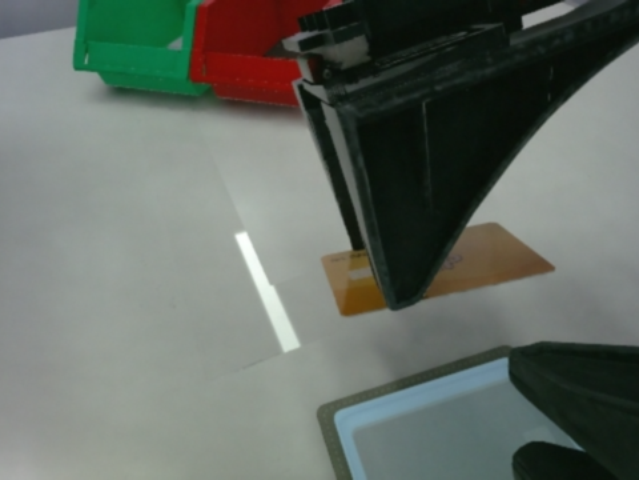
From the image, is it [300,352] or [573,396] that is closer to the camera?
[573,396]

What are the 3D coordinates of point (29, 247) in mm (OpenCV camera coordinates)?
(-189, 5, 350)

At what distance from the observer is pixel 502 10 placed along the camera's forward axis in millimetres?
173

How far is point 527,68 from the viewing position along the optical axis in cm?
14.7

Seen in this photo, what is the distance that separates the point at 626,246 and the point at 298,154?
24.3 centimetres

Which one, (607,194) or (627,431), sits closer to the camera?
(627,431)

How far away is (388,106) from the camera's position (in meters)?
0.132

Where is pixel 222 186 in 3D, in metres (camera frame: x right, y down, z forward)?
(-0.071, -0.040, 0.385)

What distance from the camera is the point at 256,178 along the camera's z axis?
1.279ft

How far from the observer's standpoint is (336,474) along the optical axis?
8.57 inches

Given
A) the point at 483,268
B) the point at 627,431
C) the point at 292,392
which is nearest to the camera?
the point at 627,431

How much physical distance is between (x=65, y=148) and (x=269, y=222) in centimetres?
20.9

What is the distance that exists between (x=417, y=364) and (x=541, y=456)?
11.7cm

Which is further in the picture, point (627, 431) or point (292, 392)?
point (292, 392)

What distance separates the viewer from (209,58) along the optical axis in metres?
0.451

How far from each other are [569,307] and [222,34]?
1.237 ft

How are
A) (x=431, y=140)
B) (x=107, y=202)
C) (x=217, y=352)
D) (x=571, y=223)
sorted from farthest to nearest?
(x=107, y=202) → (x=571, y=223) → (x=217, y=352) → (x=431, y=140)

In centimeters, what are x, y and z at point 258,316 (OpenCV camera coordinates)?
(-3.3, 4.3, 28.9)

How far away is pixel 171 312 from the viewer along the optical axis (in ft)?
0.973

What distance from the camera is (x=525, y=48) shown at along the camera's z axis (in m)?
0.132

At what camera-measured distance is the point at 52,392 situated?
0.264 metres

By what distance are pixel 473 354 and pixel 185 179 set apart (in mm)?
249

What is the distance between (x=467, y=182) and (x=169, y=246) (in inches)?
8.96
